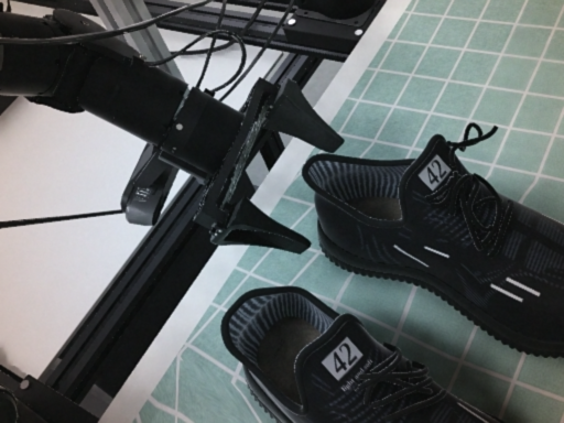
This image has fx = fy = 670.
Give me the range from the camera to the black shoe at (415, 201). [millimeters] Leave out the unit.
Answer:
472
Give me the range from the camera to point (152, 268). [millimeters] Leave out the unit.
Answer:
725
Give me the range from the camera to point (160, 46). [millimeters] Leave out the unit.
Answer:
626
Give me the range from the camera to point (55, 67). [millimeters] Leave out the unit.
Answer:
472
